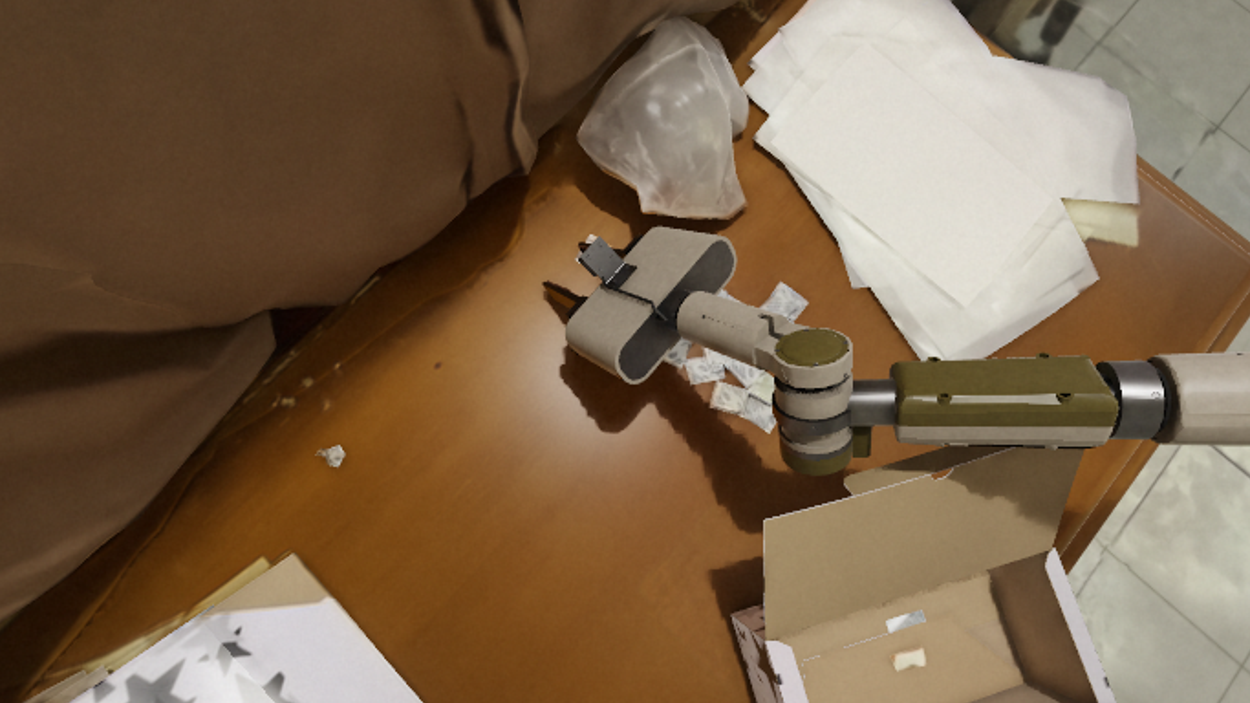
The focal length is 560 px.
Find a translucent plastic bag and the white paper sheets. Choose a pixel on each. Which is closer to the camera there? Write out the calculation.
Translucent plastic bag: pixel (663, 138), depth ≈ 55.6 cm
White paper sheets: pixel (910, 189), depth ≈ 64.2 cm
Depths: 55.6 < 64.2
Closer to the camera: translucent plastic bag
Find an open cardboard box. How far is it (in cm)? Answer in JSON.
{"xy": [908, 540], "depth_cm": 44.3}
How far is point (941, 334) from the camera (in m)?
0.626
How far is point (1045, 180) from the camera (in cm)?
66.3
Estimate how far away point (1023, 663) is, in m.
0.569
